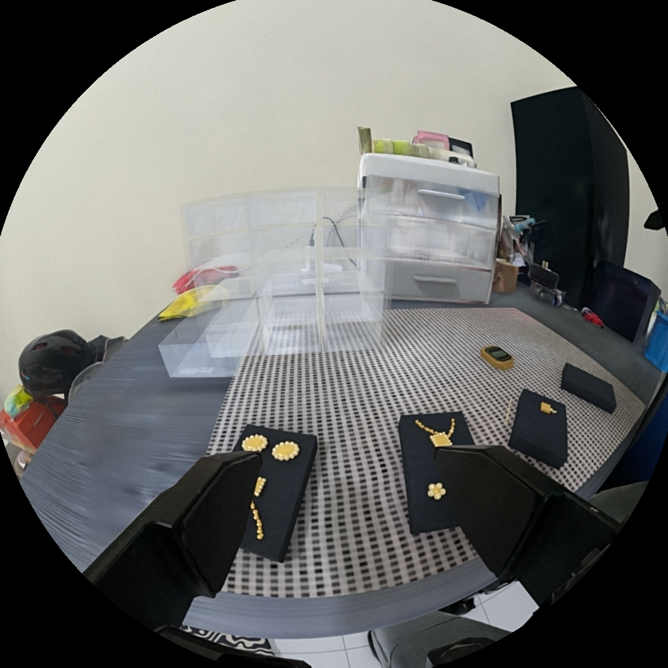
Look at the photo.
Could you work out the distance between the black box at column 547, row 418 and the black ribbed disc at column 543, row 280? 0.477 m
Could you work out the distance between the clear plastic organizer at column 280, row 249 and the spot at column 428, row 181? 0.271 m
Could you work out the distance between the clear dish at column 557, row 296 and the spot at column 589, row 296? 0.118 m
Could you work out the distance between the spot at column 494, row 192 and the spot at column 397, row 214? 0.181 m
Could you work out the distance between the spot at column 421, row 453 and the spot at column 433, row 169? 0.373 m
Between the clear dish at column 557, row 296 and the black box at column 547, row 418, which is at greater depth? the clear dish
